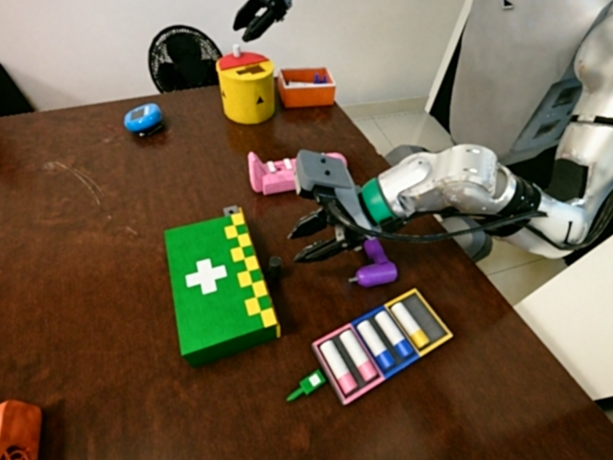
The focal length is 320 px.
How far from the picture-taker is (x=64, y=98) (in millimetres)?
1480

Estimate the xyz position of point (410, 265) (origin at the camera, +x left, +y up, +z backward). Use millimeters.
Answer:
(-168, -57, -503)

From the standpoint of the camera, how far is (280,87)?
30.34 inches

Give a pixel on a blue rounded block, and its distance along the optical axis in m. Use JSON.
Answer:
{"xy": [144, 125], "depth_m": 0.637}

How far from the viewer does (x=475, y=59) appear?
45.1 centimetres

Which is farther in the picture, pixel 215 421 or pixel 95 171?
pixel 95 171

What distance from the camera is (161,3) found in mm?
1313

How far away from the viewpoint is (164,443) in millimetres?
346

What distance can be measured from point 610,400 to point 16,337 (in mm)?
885

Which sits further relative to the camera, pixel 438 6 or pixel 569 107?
pixel 438 6

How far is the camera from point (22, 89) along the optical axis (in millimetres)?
1405

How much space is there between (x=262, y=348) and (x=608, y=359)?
44.6 centimetres

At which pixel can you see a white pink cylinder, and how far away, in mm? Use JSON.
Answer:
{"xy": [357, 351], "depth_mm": 397}

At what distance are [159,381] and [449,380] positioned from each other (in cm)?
36.1

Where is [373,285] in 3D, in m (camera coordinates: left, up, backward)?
(-0.103, -0.085, -0.477)

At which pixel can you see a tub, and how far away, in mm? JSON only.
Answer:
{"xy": [318, 97], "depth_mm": 749}

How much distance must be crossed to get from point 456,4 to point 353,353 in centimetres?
200.3

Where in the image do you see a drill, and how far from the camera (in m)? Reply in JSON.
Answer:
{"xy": [386, 272], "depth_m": 0.461}

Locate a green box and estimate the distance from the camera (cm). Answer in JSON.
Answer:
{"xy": [226, 301], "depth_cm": 39.0}

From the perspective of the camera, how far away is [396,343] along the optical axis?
0.408 m

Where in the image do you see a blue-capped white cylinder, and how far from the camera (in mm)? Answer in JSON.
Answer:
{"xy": [402, 345], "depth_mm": 403}

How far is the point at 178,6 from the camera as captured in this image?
133.6 centimetres

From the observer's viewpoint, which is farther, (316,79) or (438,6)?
(438,6)
